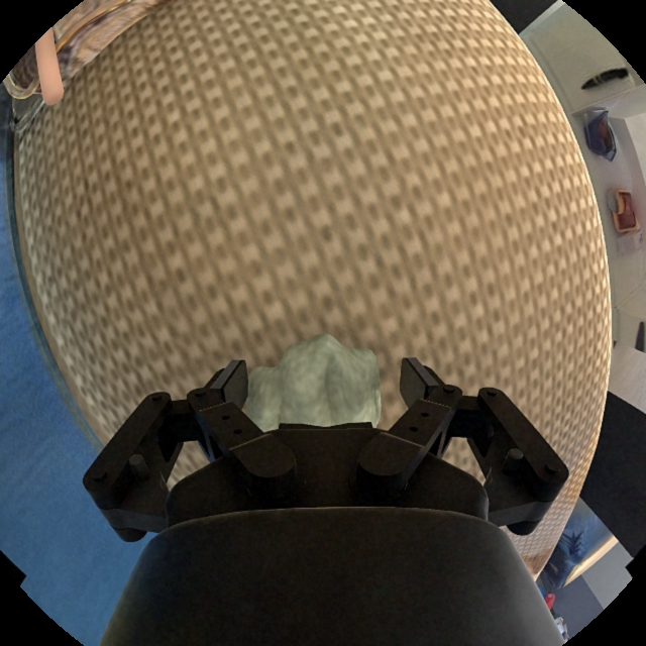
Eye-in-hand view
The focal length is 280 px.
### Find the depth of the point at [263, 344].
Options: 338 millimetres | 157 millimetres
157 millimetres

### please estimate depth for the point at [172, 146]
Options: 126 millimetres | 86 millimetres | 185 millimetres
126 millimetres

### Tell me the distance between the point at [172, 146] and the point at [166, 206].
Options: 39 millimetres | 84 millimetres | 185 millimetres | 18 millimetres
39 millimetres

